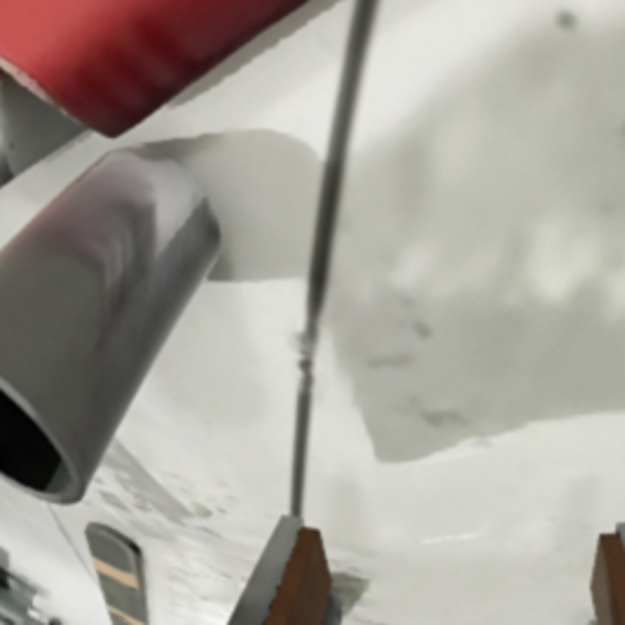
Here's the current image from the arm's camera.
Prompt: Check: the point at (104, 108) nearer than 4 cm to camera?
Response: no

Prompt: camera to the point at (80, 221) distance pls
Report lengths in cm.
Response: 6.7

Prompt: How far is the point at (324, 595) from me, looking through this camera, in cm?
Response: 9.1

Prompt: camera to the point at (209, 228) distance pls
Report lengths in cm.
Response: 8.4

